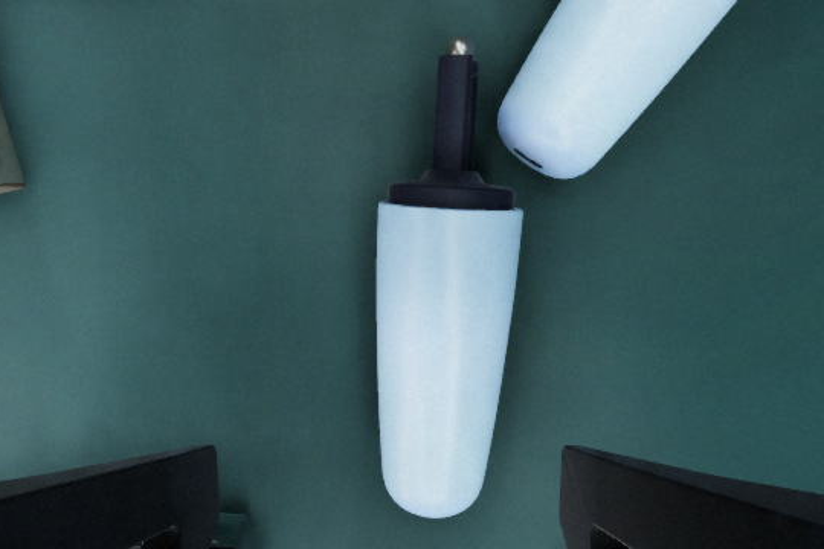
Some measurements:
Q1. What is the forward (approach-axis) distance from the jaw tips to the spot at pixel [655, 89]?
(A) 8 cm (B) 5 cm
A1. B

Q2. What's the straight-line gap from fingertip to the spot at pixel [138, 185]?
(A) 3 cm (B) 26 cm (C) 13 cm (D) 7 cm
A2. C

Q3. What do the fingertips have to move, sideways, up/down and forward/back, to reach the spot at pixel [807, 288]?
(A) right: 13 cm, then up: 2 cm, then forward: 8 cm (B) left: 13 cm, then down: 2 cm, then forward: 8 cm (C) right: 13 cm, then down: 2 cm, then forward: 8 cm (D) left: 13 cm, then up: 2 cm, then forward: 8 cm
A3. A

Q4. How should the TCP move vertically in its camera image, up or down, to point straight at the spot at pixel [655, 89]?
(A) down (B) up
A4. B

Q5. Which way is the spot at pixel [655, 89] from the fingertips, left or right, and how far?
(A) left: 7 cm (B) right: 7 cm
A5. B

